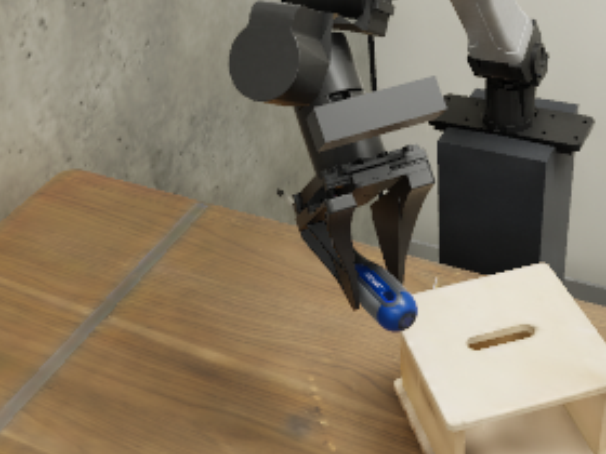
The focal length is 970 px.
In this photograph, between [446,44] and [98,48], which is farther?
[446,44]

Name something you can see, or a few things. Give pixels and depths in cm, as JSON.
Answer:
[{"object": "wooden box", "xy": [514, 359], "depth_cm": 79.2}]

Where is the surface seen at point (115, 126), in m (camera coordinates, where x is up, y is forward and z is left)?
(0.142, 1.367, 0.265)

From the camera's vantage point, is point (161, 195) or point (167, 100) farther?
point (167, 100)

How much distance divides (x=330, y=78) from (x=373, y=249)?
38.9 cm

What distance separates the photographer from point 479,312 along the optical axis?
839 millimetres

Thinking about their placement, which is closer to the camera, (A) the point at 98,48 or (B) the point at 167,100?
(A) the point at 98,48

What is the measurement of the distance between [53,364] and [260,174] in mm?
825

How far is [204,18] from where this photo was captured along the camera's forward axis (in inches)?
58.96

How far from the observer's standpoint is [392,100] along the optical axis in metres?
0.665

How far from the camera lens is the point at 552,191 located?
1267mm

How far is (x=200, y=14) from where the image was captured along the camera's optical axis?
58.46 inches

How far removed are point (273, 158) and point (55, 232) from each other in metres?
0.678

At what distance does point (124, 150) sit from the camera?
139.7 cm

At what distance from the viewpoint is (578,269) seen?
7.006ft

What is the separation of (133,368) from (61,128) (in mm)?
422

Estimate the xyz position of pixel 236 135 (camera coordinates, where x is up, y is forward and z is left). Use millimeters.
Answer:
(157, 1661, 113)

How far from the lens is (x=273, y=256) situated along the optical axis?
110.1cm
